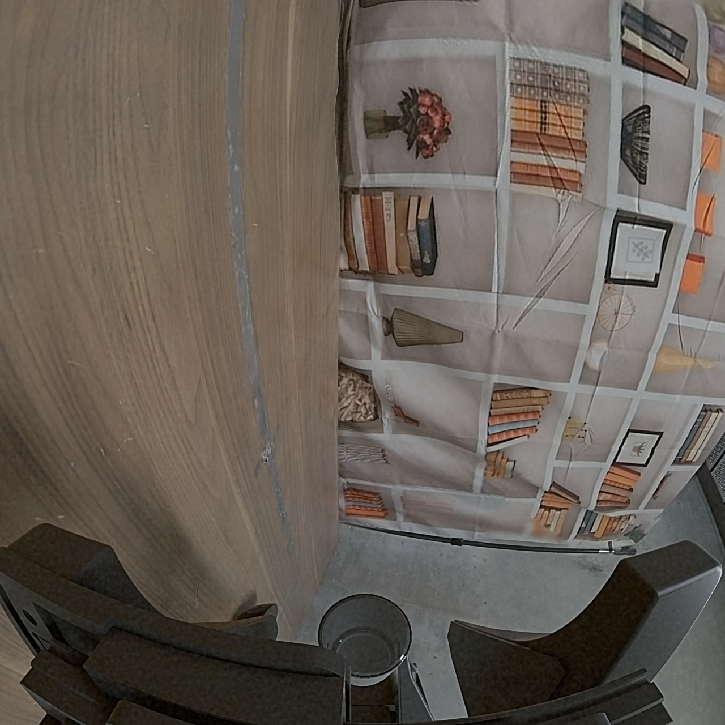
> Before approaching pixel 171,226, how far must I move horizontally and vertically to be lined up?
Left: 14 centimetres, up: 19 centimetres
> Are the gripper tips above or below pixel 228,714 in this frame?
Above
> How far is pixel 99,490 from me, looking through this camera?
~19 centimetres
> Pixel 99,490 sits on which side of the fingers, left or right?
Left
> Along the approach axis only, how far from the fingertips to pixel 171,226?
~12 centimetres
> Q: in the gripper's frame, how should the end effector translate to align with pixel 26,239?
Left: 17 centimetres, up: 17 centimetres
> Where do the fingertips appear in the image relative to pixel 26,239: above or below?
Below
